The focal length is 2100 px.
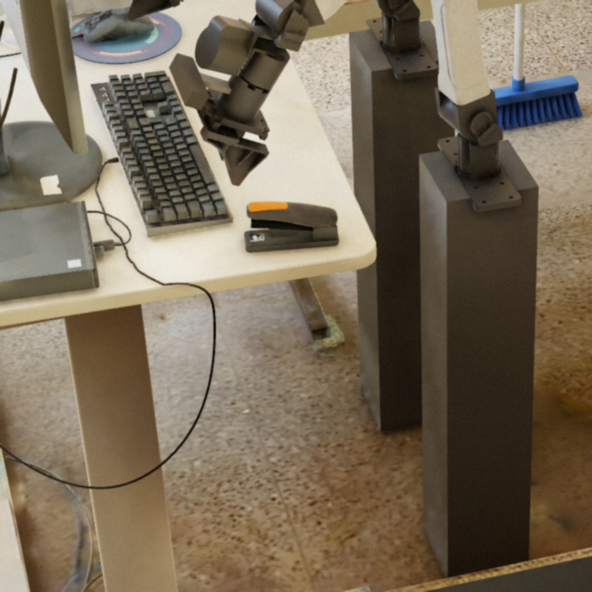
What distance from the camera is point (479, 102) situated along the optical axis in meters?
2.99

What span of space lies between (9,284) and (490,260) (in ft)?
2.38

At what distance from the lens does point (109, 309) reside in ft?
9.65

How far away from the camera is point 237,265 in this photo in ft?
9.55

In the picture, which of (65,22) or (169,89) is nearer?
(65,22)

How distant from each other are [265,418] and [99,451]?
0.79m

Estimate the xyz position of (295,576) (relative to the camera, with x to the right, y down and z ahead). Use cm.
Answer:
(-0.1, 46.8, 348.8)

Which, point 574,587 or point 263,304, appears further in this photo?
point 263,304

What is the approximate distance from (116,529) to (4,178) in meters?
0.56

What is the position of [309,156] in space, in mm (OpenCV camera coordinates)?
(20, -209, 3144)

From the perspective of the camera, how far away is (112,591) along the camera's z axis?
323.9cm

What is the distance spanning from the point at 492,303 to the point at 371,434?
0.69 metres

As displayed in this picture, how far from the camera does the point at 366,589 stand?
11.149 ft

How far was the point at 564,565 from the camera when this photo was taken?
3345mm

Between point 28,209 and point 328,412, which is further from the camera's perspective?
point 328,412

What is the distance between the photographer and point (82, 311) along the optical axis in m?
2.87

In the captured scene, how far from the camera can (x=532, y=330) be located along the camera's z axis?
3197mm
